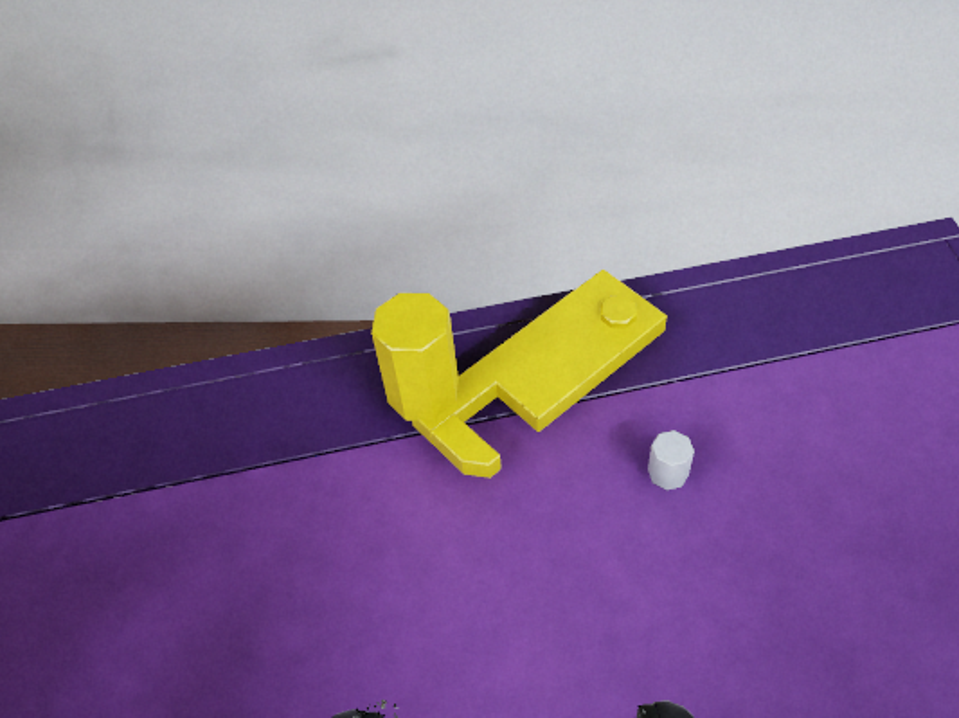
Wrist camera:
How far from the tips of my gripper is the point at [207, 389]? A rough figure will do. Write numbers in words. twelve centimetres
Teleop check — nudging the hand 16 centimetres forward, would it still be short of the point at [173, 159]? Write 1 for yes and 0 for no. 1
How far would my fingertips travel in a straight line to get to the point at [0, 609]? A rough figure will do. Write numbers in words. twelve centimetres
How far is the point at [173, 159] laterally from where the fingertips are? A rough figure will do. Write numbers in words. sixteen centimetres to the left
